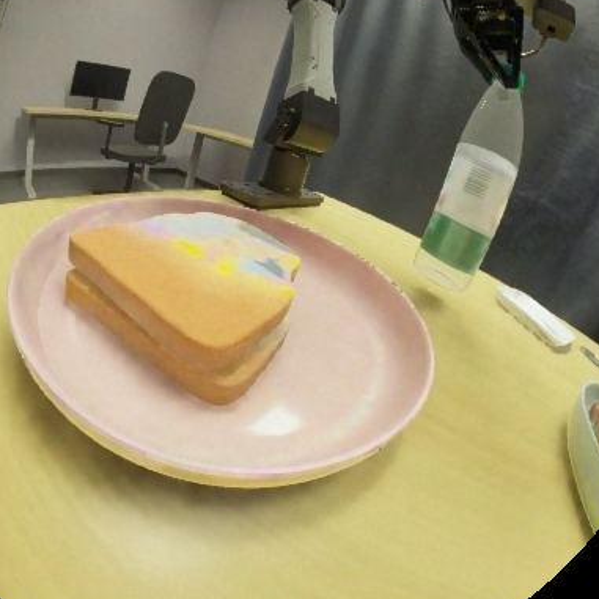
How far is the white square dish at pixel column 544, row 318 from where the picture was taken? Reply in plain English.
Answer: The depth of the white square dish at pixel column 544, row 318 is 37.8 cm.
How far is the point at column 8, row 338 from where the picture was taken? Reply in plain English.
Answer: The depth of the point at column 8, row 338 is 7.9 cm.
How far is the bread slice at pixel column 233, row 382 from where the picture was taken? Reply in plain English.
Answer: The depth of the bread slice at pixel column 233, row 382 is 9.6 cm.
